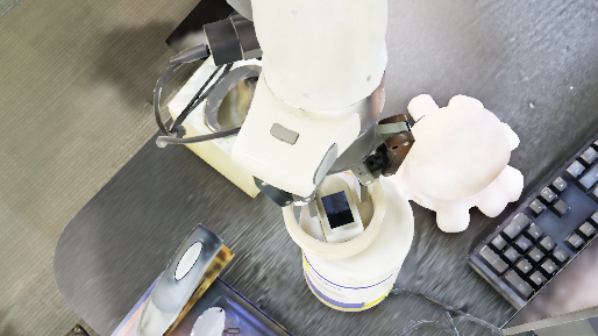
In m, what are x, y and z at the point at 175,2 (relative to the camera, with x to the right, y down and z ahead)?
(-0.268, -0.357, 1.985)

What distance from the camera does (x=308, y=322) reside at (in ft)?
3.450

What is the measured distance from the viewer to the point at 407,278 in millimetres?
1064

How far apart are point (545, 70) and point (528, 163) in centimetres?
12.3

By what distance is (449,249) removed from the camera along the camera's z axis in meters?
1.073

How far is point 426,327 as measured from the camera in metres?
1.047

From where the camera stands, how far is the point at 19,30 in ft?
6.478

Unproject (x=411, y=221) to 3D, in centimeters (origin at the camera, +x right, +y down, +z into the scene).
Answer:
(10.7, 5.1, 86.9)

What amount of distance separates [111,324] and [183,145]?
232 millimetres

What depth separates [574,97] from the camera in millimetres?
1125

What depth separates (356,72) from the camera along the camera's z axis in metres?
0.604

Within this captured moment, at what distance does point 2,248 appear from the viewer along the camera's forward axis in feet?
6.012

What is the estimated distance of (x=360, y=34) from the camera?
56.5 cm

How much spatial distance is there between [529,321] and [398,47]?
0.431 metres

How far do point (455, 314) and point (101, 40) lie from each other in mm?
1180

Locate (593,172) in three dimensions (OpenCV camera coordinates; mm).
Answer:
(340, 6, 1061)

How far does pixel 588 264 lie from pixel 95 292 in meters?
0.553
